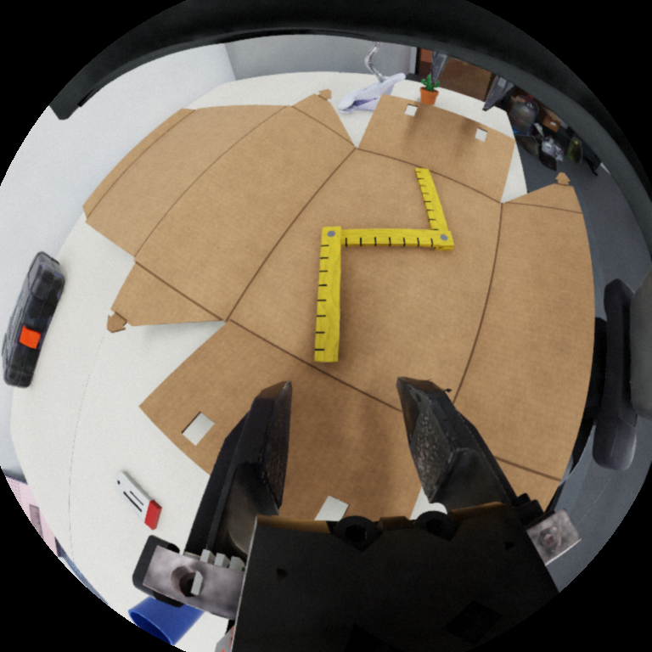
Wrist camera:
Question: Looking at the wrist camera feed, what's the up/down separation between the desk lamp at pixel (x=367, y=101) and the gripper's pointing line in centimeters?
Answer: 28.6 cm up

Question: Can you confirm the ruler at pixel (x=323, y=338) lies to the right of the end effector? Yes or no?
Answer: no

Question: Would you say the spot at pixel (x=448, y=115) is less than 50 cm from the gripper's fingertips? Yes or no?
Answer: yes

